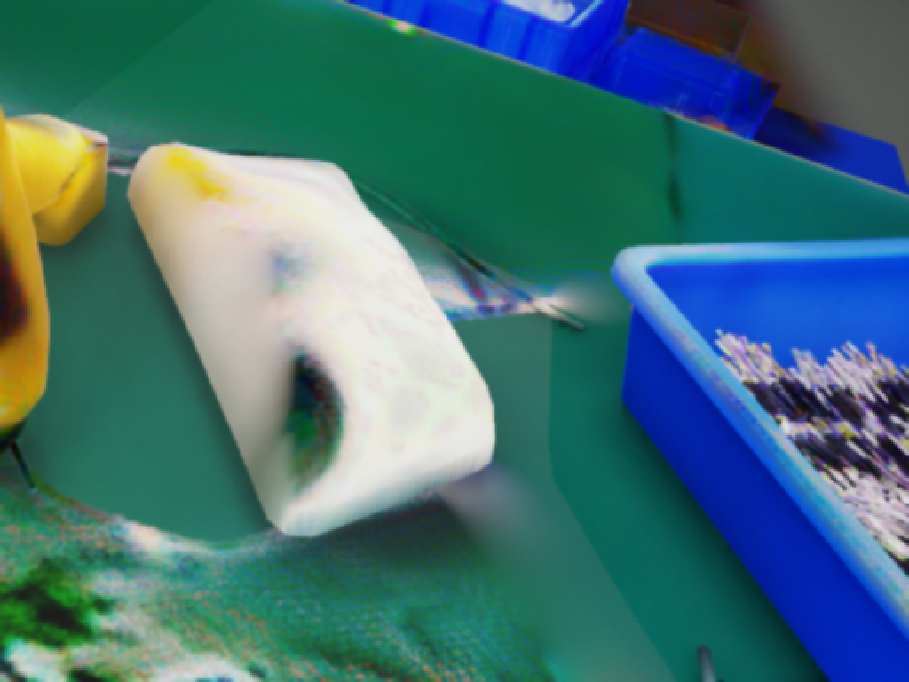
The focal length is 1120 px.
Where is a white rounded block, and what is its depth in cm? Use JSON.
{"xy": [313, 313], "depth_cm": 43.0}
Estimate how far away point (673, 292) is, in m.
0.51
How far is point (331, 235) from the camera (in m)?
0.46
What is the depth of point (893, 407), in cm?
53.7
